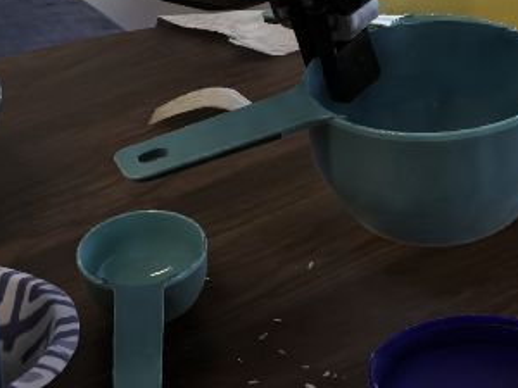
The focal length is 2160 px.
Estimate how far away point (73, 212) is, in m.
1.125
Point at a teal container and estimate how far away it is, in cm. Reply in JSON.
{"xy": [456, 123], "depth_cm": 79.1}
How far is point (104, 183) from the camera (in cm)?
115.8
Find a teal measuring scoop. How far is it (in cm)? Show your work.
Pixel: (164, 256)
Opposite edges: (91, 299), (196, 299)
Apparent span = 196 − 91 = 105 px
Actual span ≈ 4.8 cm
Depth = focal length × actual span ÷ apparent span = 2160 × 4.8 ÷ 105 = 98.7 cm
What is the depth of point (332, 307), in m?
1.015
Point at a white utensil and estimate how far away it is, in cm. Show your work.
Pixel: (195, 99)
Opposite edges: (155, 111), (241, 95)
Apparent span = √((241 − 155)² + (111 − 95)²) = 87 px
Actual span ≈ 5.0 cm
Depth = focal length × actual span ÷ apparent span = 2160 × 5.0 ÷ 87 = 124.1 cm
